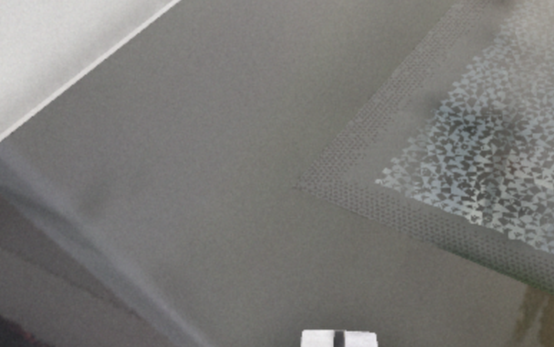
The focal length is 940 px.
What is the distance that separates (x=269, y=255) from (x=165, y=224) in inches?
0.85

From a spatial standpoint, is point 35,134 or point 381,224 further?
point 35,134

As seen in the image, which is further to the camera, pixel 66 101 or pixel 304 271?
pixel 66 101

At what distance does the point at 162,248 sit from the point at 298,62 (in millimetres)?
64

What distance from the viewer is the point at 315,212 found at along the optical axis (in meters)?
0.182

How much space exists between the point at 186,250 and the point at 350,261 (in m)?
0.030

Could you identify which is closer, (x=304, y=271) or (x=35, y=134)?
(x=304, y=271)

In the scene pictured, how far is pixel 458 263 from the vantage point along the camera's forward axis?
172 millimetres

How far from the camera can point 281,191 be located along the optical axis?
0.187 meters

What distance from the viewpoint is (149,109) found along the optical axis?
0.206 metres

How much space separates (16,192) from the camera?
18.8 centimetres

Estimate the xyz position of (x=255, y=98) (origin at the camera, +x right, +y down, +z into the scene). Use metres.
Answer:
(-0.005, -0.017, 0.209)

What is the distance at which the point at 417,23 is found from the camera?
230 millimetres

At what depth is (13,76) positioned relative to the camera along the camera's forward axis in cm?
21.3

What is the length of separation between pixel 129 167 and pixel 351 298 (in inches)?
2.19

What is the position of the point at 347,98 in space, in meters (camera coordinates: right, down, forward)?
(0.015, -0.017, 0.209)

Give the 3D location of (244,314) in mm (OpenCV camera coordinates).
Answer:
(-6, 25, 164)

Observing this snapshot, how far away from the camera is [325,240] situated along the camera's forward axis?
0.580 ft

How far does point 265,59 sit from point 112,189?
53 millimetres

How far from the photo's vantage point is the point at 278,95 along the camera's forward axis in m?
0.210
